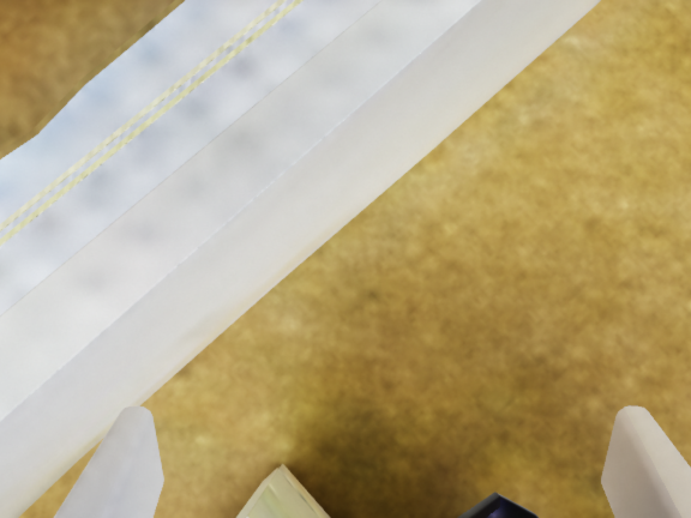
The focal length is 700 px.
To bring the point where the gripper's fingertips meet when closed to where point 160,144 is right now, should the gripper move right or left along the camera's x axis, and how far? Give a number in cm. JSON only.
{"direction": "left", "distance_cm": 6.0}

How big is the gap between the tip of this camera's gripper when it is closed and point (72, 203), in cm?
12.3

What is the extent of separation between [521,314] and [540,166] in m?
0.097

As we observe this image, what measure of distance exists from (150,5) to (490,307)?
0.294m

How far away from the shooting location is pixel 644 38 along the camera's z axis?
0.464 meters

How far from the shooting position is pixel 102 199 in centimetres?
19.8

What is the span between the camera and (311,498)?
412 mm

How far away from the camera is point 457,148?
45.1 cm

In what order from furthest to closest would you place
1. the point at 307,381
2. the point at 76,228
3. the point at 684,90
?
the point at 684,90 → the point at 307,381 → the point at 76,228

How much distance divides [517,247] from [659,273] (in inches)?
3.60

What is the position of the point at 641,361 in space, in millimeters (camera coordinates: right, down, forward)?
(184, 64, 433)

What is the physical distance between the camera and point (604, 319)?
0.437 metres

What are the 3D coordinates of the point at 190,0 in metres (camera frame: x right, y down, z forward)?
(-0.046, -0.077, 0.209)

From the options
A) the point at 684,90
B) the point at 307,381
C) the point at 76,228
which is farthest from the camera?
the point at 684,90

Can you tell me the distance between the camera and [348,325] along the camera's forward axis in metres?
0.434

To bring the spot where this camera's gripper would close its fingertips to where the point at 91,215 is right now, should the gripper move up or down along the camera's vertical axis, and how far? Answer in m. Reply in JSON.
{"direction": "up", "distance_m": 0.044}

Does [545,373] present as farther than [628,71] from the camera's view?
No

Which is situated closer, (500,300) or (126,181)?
(126,181)

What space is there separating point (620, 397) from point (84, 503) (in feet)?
1.296

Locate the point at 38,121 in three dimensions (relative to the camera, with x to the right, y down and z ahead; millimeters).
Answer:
(-87, -39, 199)

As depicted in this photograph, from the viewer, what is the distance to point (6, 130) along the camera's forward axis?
0.199 meters

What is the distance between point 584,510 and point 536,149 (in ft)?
0.742

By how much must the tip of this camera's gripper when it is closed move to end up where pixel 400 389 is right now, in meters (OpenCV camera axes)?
(0.027, 0.048, 0.308)

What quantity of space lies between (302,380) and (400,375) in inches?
2.36

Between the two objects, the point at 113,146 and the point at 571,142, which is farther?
the point at 571,142

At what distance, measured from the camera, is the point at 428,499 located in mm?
420

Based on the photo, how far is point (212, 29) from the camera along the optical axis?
0.680 ft
